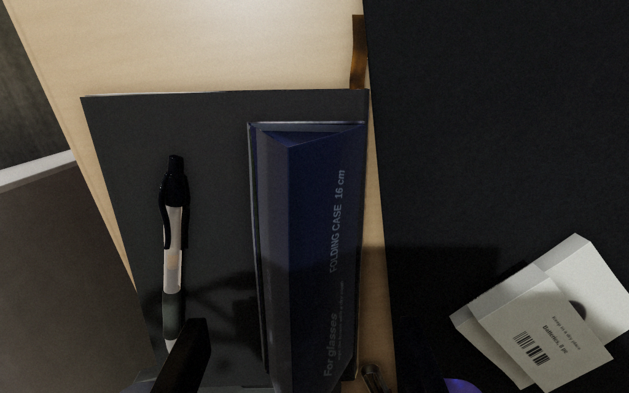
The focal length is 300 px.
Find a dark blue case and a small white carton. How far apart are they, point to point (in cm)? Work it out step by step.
Dark blue case: at (313, 213), depth ≈ 13.0 cm
Small white carton: at (531, 295), depth ≈ 18.1 cm
Gap in the image plane ≈ 13.9 cm
Depth gap = 18.1 - 13.0 = 5.1 cm
Total distance = √(gap in the image plane² + depth gap²) = √(13.9² + 5.1²) = 14.8 cm
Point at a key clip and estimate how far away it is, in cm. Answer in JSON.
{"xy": [370, 369], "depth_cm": 23.7}
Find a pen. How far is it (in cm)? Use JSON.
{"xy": [176, 189], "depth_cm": 16.4}
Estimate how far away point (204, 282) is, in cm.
19.7
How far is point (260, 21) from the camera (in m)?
0.158
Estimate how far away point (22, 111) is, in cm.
90.5
